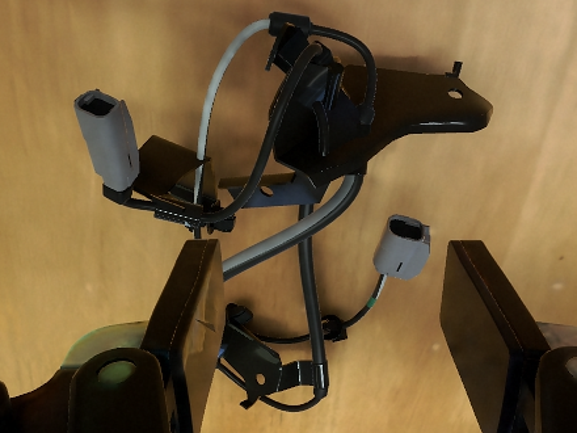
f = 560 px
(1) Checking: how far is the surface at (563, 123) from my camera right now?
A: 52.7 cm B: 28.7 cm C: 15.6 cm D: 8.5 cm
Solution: B
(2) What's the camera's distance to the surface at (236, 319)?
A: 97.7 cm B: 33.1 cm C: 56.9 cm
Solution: B
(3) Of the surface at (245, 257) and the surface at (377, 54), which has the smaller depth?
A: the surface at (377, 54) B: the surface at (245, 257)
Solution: B
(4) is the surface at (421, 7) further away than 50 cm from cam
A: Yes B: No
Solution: B
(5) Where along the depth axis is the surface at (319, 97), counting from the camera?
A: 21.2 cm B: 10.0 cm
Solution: A
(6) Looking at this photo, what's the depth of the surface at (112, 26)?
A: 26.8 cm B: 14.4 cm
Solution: A
